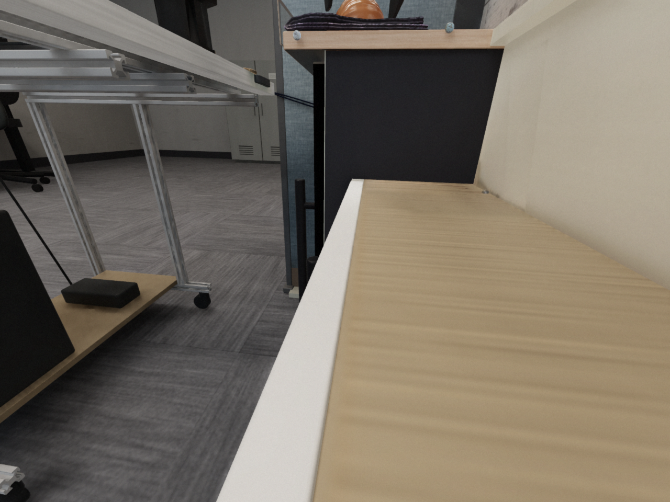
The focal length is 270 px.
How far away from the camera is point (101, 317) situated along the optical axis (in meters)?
0.57

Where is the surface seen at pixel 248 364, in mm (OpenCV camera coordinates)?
(-184, 243, 577)

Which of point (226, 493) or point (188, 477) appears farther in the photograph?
point (188, 477)

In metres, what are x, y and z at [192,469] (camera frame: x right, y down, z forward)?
(-0.210, 0.322, 0.398)

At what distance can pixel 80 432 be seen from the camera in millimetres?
443

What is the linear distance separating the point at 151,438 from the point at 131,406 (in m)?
0.09

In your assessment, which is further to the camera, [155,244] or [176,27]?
[155,244]

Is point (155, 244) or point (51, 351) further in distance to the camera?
point (155, 244)

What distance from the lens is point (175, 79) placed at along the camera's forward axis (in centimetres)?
32.7

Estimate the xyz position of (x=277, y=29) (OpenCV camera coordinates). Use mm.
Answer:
(-124, -482, 587)

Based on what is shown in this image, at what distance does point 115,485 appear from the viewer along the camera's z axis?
0.38 metres

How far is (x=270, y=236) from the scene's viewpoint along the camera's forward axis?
1.26m

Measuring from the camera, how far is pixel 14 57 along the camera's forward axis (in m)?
0.24

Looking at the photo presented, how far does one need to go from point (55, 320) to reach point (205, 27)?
0.51m

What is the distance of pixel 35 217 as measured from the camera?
143.8 cm

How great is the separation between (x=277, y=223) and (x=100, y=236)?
0.79 metres

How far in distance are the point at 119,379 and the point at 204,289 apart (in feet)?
0.83

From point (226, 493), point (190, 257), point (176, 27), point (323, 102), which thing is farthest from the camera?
point (190, 257)

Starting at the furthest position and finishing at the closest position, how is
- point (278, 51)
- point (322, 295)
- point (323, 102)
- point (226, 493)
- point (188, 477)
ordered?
1. point (278, 51)
2. point (188, 477)
3. point (323, 102)
4. point (322, 295)
5. point (226, 493)

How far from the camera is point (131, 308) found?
1.973ft

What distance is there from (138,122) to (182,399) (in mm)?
558

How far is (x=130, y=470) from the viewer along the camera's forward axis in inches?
15.57

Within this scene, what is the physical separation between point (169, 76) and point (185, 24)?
0.263ft
